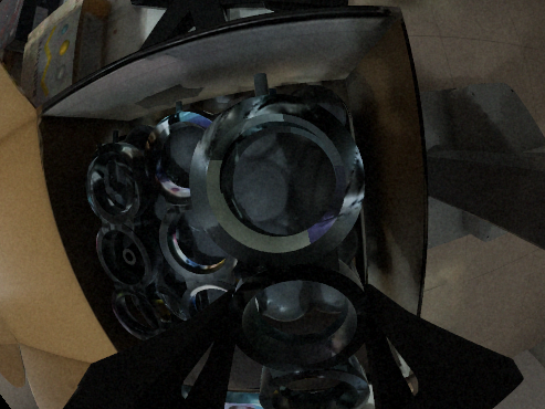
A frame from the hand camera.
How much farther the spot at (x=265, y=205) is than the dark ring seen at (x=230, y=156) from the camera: 7.7 centimetres.
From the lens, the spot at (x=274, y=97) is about 7.4 centimetres away.
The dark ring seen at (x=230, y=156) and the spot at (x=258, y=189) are 7.6 centimetres apart.
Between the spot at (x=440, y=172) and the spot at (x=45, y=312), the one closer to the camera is the spot at (x=45, y=312).
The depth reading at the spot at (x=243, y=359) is 20.6 centimetres.
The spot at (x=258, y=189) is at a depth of 16.7 centimetres.
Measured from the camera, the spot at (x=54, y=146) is 15.1 centimetres away.
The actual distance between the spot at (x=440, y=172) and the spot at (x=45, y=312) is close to 76.7 centimetres.
